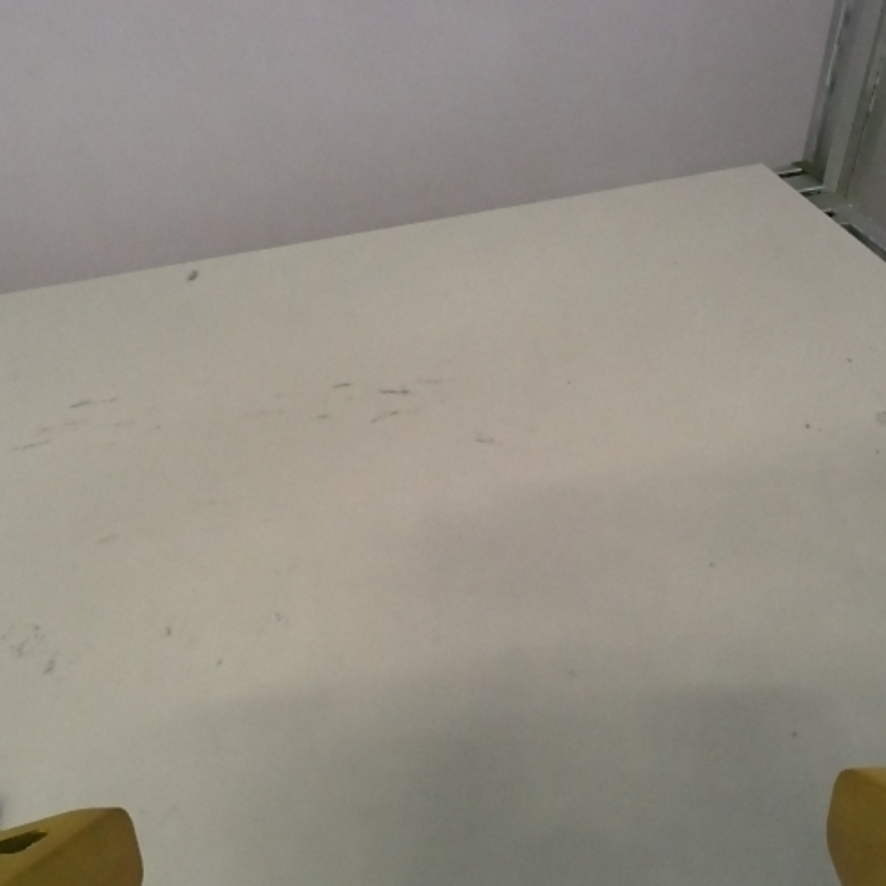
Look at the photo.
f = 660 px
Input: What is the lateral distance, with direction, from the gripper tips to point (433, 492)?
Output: 1.3 centimetres left
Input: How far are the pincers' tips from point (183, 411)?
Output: ~24.9 centimetres
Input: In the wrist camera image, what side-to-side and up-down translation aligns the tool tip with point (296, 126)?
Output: 9.6 centimetres left / 15.0 centimetres up
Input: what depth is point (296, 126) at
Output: ~37.4 centimetres
